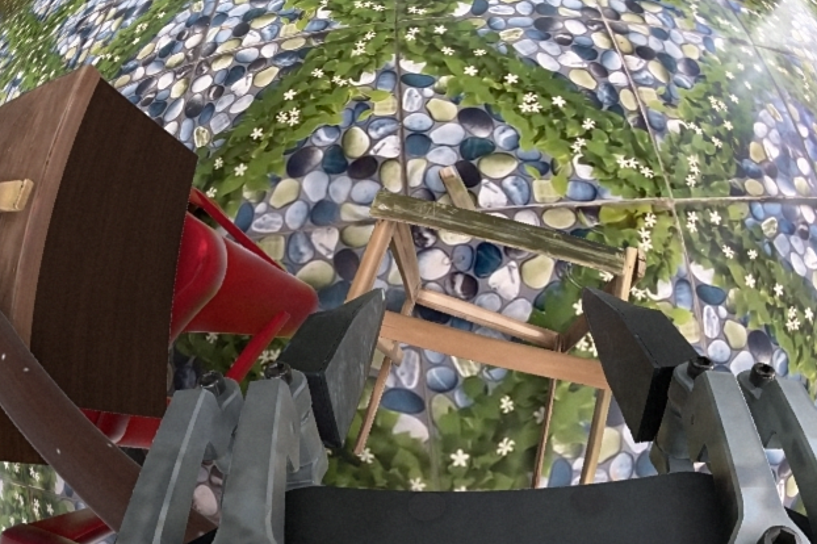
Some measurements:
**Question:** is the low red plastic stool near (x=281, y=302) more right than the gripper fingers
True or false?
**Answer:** false

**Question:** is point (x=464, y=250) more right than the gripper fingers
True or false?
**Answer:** false

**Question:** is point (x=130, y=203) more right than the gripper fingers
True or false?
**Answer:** false

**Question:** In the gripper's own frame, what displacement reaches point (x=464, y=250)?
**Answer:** left: 13 millimetres, down: 115 millimetres, forward: 415 millimetres

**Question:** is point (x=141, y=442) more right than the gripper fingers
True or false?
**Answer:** false

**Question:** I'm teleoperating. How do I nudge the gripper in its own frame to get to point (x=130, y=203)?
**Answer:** left: 256 millimetres, up: 20 millimetres, forward: 116 millimetres

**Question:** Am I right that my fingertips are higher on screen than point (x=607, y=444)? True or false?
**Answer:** true

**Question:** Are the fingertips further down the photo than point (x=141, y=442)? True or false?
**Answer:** false

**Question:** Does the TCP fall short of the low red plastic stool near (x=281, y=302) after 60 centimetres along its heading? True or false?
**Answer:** false

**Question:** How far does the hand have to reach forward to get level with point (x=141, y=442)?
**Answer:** 109 millimetres

